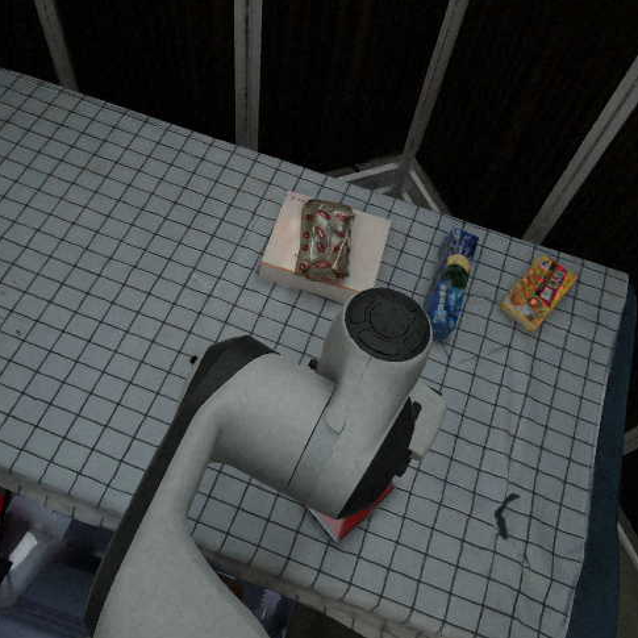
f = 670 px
closest to cam between the spot at pixel (509, 179) and the yellow snack box at (536, 286)?
yellow snack box at (536, 286)
Need depth of the blue box at (449, 295) from the camera. (Unit: feet) Roughly is fine. Just the number.
4
The foil bag at (316, 262): more than 6.6 feet from the lens or not? (yes/no)
No
Which one is less deep in the scene, the spot at pixel (582, 353) or the spot at pixel (142, 90)?
spot at pixel (582, 353)
Estimate the distance from the camera to the spot at pixel (622, 62). (Unit: feet) Roughly is fine. Just the number.
4
Can you tell how far the spot at pixel (397, 257) is from the camera? (Unit: feet) Roughly is fine. Just the number.
4
How far does the camera sit from the spot at pixel (614, 328)? (Unit: feet) Roughly is fine. Just the number.
4
